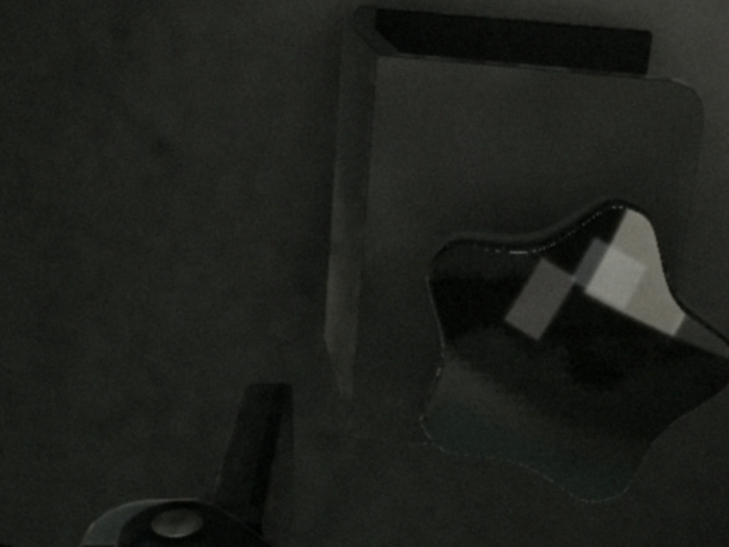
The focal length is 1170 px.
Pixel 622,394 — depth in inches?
7.2 inches from the camera.
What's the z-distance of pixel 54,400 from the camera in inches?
Roughly 13.3 inches from the viewpoint.
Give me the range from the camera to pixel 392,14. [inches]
I'd estimate 11.3 inches.
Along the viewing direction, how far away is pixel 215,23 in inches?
Maybe 11.8 inches.
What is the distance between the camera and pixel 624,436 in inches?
That's 7.3 inches.
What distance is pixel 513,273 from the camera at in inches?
I'd estimate 7.1 inches.
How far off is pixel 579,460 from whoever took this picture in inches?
Close to 7.4 inches.
